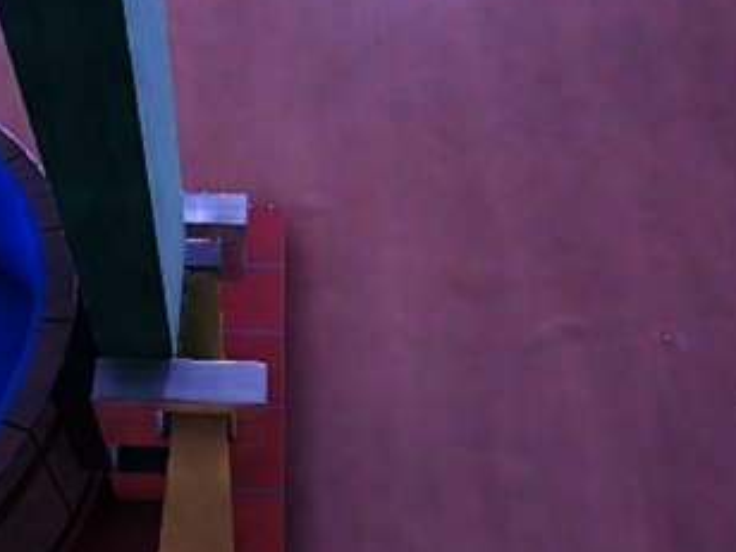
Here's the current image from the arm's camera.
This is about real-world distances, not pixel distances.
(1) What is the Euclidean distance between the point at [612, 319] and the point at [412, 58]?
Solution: about 109 mm
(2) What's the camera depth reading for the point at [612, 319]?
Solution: about 208 mm
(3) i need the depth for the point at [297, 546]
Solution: about 155 mm
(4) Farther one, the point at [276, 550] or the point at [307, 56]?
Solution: the point at [307, 56]
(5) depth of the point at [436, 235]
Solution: about 217 mm
